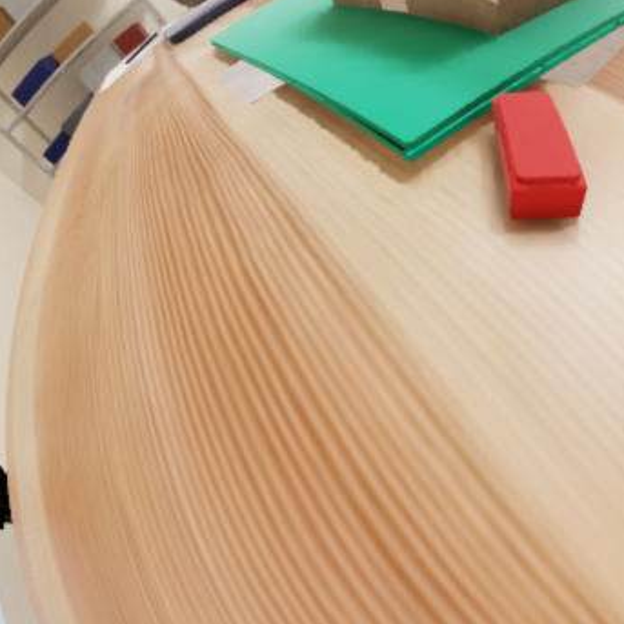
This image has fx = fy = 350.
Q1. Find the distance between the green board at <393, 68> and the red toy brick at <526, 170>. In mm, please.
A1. 61 millimetres

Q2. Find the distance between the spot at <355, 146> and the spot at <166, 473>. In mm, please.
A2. 101 millimetres

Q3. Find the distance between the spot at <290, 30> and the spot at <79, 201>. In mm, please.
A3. 175 millimetres

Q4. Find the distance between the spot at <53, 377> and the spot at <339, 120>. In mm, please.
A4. 150 millimetres

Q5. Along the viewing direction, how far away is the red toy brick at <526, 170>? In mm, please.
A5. 51 millimetres

